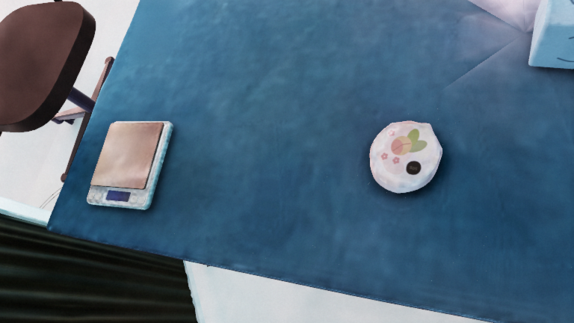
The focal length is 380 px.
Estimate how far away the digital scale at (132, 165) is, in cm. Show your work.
Physical size ≈ 12.3 cm
Edges: (116, 206), (141, 121)
Size in pixels = √((141 − 116)² + (206 − 121)²) = 89 px
Distance = focal length × physical size / size in pixels = 380 × 12.3 / 89 = 52.5 cm
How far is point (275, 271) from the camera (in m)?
0.410
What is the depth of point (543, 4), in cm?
37.9
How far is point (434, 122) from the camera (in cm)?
41.5
